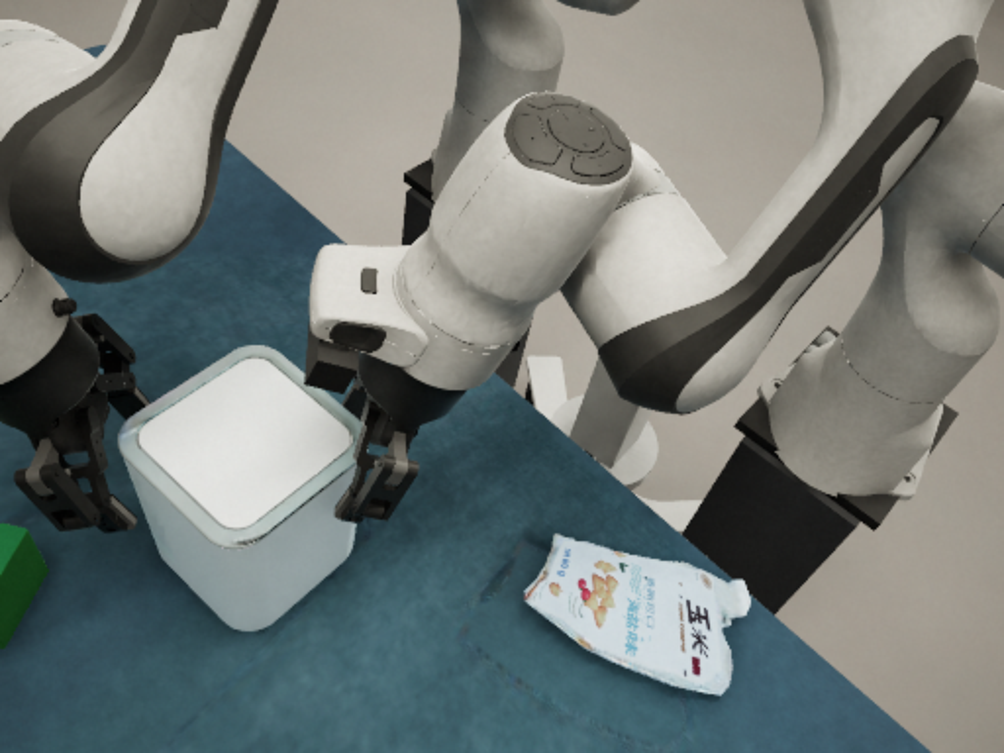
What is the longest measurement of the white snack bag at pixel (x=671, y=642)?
0.169m

